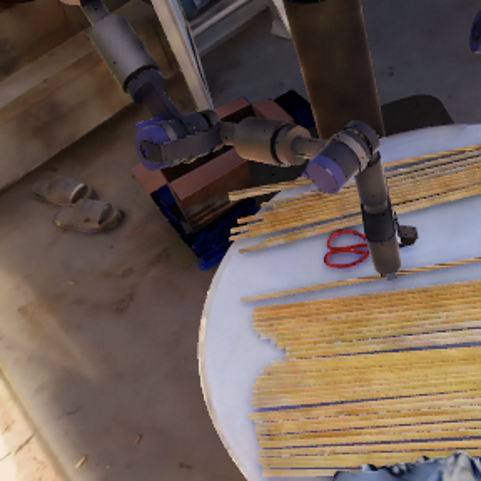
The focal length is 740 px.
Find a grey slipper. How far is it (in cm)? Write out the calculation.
Location: (101, 212)
Edges: (86, 199), (86, 232)
Span in the image = 232 - 199 = 33 px
True span ≈ 12.3 cm
Depth = focal length · true span / span in the image = 740 · 12.3 / 33 = 275.8 cm
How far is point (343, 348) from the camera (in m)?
1.232
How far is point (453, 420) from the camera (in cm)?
110.2
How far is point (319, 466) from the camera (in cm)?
110.3
